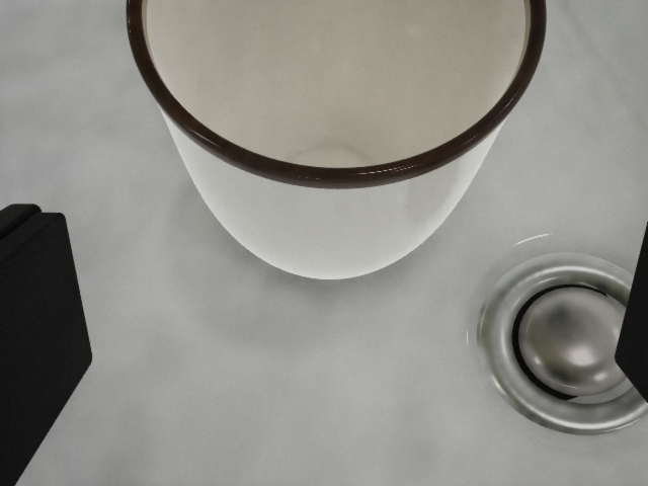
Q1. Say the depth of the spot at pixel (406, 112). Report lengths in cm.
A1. 17.8 cm

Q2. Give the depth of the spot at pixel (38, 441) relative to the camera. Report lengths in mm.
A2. 64 mm

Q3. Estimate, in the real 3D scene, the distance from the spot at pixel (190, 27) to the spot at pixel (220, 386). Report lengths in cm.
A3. 10.2 cm

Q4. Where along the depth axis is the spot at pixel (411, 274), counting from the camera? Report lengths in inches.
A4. 7.4 in

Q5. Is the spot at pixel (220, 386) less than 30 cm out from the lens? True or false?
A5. True

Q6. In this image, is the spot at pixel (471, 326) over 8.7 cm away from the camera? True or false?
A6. True

